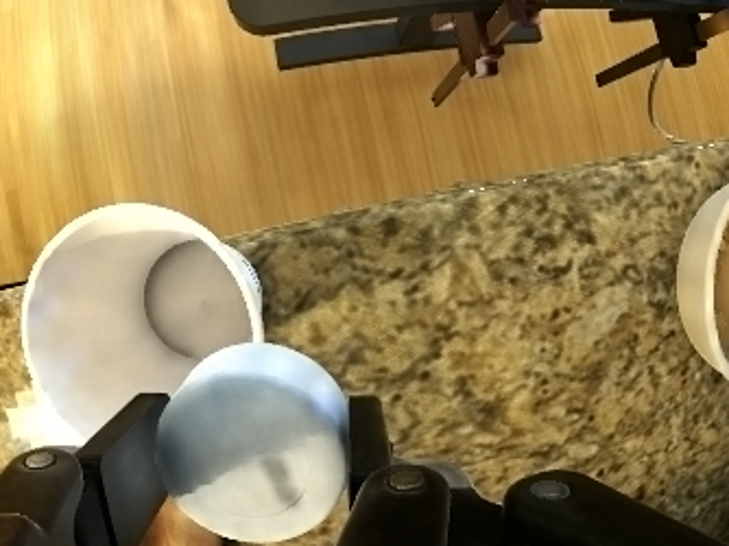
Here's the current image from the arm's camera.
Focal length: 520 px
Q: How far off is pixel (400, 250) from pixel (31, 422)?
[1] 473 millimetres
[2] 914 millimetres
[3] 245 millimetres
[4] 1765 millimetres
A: 3
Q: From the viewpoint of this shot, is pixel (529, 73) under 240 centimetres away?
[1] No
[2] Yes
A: 2
